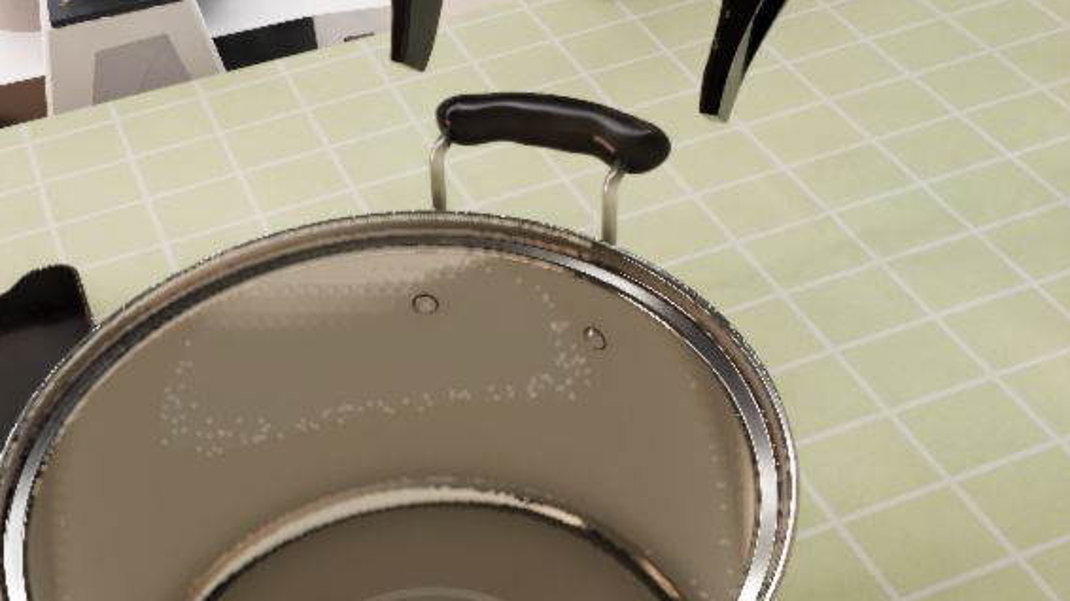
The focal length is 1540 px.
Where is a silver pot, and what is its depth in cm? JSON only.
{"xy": [331, 458], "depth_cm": 56.9}
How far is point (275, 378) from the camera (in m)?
0.536
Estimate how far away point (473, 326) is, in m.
0.530
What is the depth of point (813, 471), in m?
0.576
